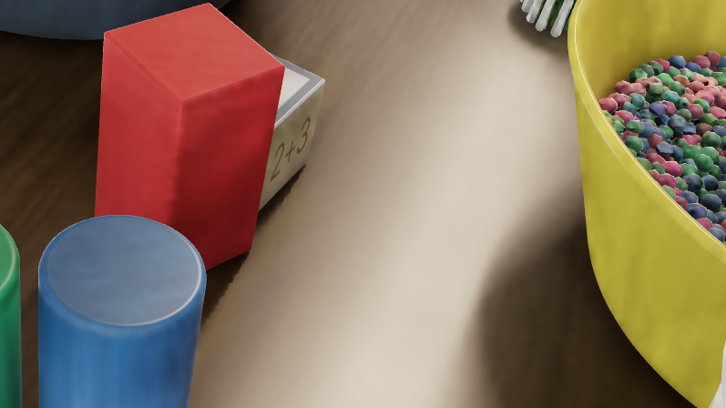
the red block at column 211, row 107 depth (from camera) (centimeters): 23.4
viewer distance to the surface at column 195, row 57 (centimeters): 23.9
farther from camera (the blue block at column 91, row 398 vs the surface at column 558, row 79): surface at column 558, row 79
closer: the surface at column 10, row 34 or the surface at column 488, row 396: surface at column 488, row 396
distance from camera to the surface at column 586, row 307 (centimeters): 29.3
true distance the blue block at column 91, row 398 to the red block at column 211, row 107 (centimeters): 7.3
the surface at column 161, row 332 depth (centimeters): 18.1
